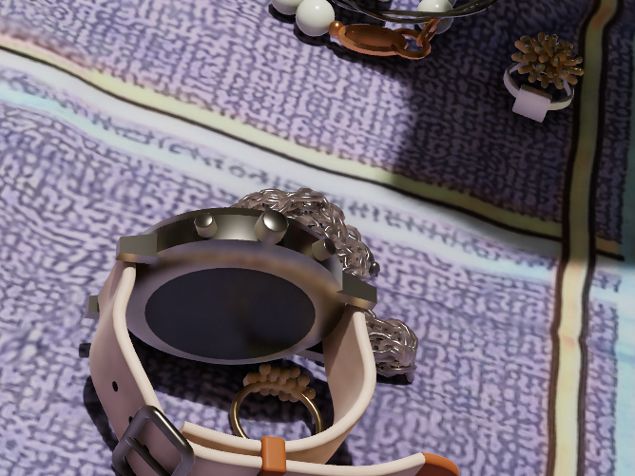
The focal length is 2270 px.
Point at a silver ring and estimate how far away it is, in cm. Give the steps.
Pixel: (533, 101)
Opposite edges: (504, 81), (566, 106)
Size in the image = sqrt((566 - 504)^2 + (106 - 81)^2) = 67 px
True size: about 1.7 cm
Depth = focal length * true size / size in the image = 2270 * 1.7 / 67 = 57.6 cm
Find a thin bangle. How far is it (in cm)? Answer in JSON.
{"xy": [379, 13], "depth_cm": 55.9}
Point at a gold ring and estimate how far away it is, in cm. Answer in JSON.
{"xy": [265, 384], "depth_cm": 44.6}
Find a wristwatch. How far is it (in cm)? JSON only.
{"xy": [275, 266], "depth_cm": 42.3}
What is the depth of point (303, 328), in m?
0.439
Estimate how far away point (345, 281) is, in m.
0.434
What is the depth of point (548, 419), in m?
0.469
